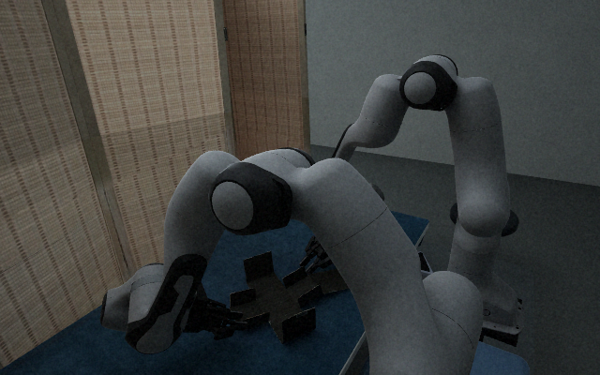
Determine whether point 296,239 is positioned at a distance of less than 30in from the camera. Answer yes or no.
No
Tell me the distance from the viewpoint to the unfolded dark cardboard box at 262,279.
45.2in
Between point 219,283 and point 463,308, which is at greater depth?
Point 219,283
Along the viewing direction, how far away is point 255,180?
17.8in
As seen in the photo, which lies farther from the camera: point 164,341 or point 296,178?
Point 164,341
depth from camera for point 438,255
94.7in
